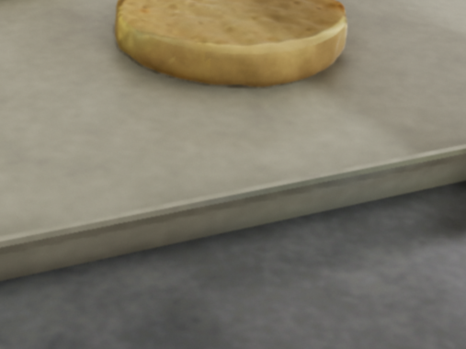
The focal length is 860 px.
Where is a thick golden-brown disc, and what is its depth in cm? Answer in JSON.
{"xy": [185, 42], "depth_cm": 27.6}
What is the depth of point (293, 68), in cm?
28.0
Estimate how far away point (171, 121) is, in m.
0.257
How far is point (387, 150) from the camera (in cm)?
24.8
